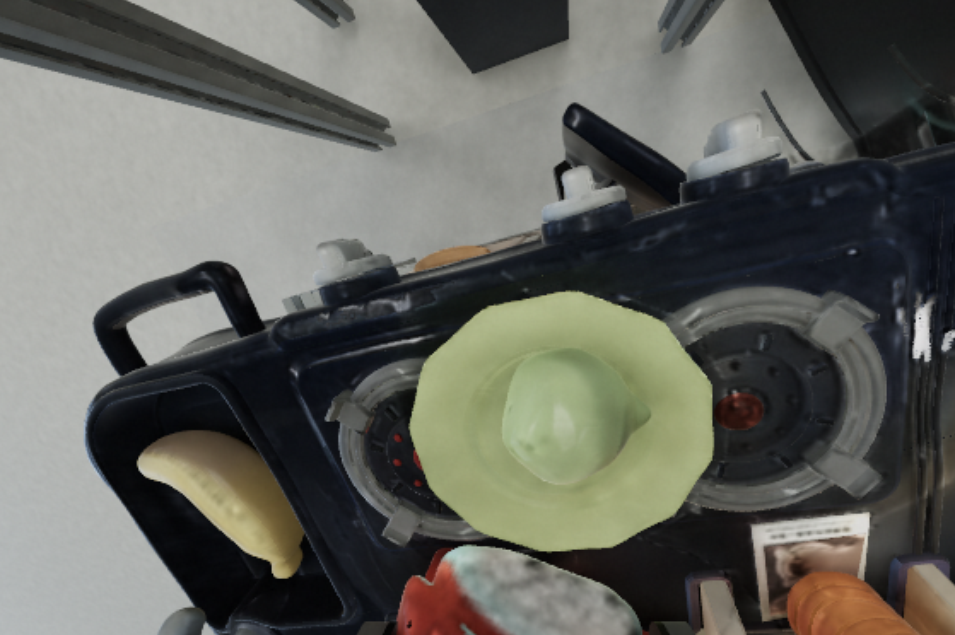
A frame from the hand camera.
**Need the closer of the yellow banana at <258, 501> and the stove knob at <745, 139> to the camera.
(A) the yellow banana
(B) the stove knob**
(B)

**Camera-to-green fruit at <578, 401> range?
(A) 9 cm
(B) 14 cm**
(A)

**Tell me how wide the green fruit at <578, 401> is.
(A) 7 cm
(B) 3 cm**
(B)

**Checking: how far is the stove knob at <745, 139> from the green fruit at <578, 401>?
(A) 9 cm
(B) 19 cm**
(A)

